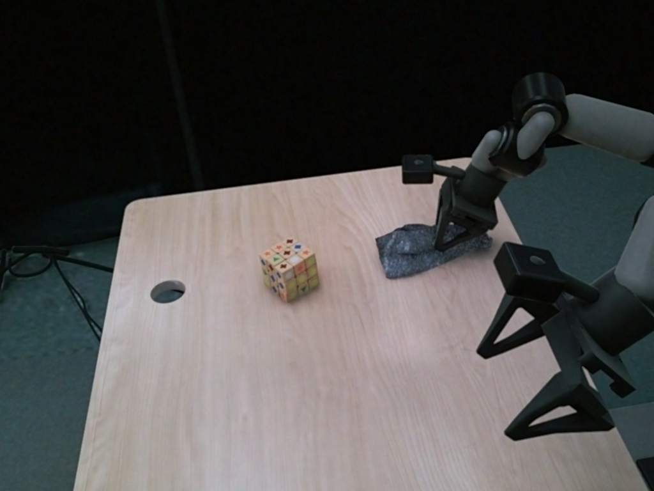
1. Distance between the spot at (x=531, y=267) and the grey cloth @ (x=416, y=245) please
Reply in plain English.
The distance separating the spot at (x=531, y=267) and the grey cloth @ (x=416, y=245) is roughly 51.7 centimetres.
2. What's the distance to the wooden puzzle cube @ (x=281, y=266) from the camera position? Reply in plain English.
The estimated depth of the wooden puzzle cube @ (x=281, y=266) from the camera is 102.3 centimetres.
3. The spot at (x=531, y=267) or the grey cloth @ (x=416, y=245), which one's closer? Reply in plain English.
Weighing the grey cloth @ (x=416, y=245) against the spot at (x=531, y=267) for camera distance, the nearer is the spot at (x=531, y=267).
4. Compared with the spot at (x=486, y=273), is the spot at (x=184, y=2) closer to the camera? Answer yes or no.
No.
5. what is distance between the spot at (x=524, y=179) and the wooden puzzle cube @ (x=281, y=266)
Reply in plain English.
The spot at (x=524, y=179) and the wooden puzzle cube @ (x=281, y=266) are 160.2 centimetres apart.
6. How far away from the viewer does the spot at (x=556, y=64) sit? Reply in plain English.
The distance between the camera and the spot at (x=556, y=64) comes out to 240.1 centimetres.
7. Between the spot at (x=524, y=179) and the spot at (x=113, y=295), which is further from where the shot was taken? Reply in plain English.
Seen from the camera, of the spot at (x=113, y=295) and the spot at (x=524, y=179) the further one is the spot at (x=524, y=179).
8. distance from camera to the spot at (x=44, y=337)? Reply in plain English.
The camera is separated from the spot at (x=44, y=337) by 204.8 centimetres.
